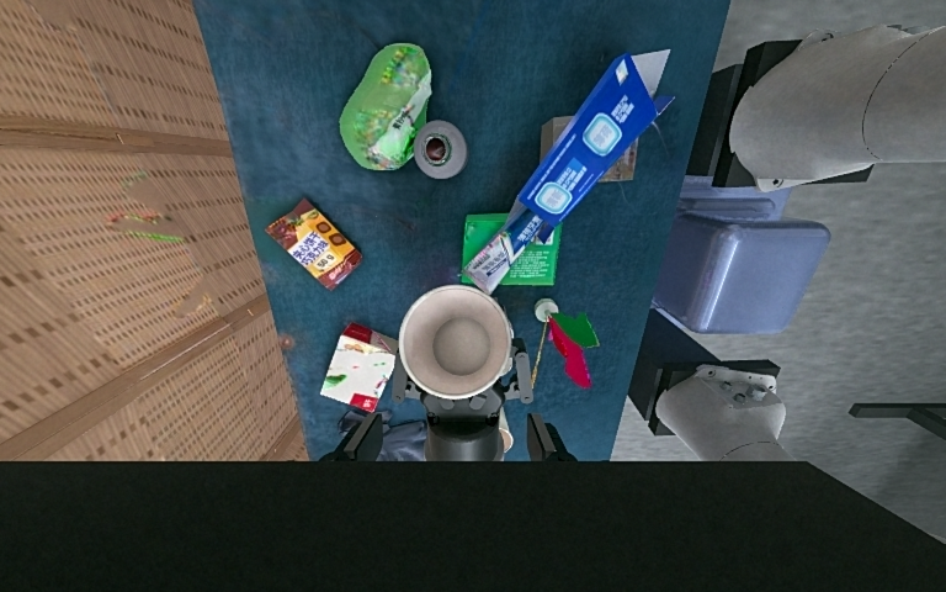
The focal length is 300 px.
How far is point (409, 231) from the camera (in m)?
0.486
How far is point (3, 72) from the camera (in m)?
0.415
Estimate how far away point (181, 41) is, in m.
0.694
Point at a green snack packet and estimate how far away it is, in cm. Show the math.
Pixel: (399, 72)
Edge pixels: (353, 92), (425, 119)
Span in pixels = sqrt((425 - 353)**2 + (119 - 92)**2) = 77 px
Real span ~ 9.8 cm
Distance = focal length * real span / span in pixels = 300 * 9.8 / 77 = 38.2 cm
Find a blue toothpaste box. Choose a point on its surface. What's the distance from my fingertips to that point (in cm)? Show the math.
Where the fingertips would meet: at (455, 423), depth ~ 18.1 cm
Blue toothpaste box: at (622, 83), depth ~ 31.0 cm
Ahead = object depth - fingertip depth = 31.0 - 18.1 = 12.9 cm
Right of the fingertips ~ 16.7 cm
Down from the fingertips ~ -29.9 cm
Straight-line distance = sqrt(ahead**2 + right**2 + down**2) = sqrt(12.9**2 + 16.7**2 + (-29.9)**2) = 36.6 cm
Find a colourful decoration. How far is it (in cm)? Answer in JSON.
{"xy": [564, 329], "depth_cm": 44.7}
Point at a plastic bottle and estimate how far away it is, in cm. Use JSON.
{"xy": [430, 147], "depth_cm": 39.7}
